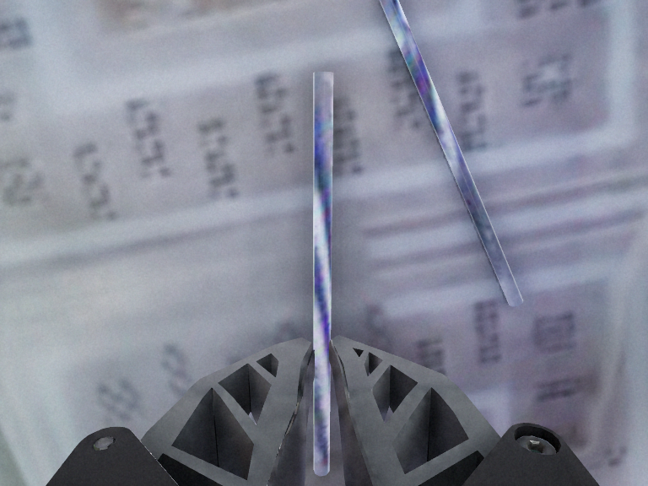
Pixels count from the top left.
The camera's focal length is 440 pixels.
Query: Camera-to-spot at pixel (401, 476) range?
Result: 6.2cm
Query: Find which of the spot at pixel (405, 391) and the spot at pixel (524, 428) lies farther from the camera.
Result: the spot at pixel (405, 391)
Query: Determine the distance from the rod at (326, 95) to the spot at pixel (433, 113).
Result: 4.3cm
Query: I'd like to know which is nearer the camera: the spot at pixel (364, 467) or the rod at (326, 95).
Result: the spot at pixel (364, 467)
Query: Would the spot at pixel (321, 371) be more than 7cm from the camera in this shot? Answer yes or no.
Result: yes
Query: How far is the spot at pixel (433, 113) from me, looking through this camera?
Result: 13.2cm
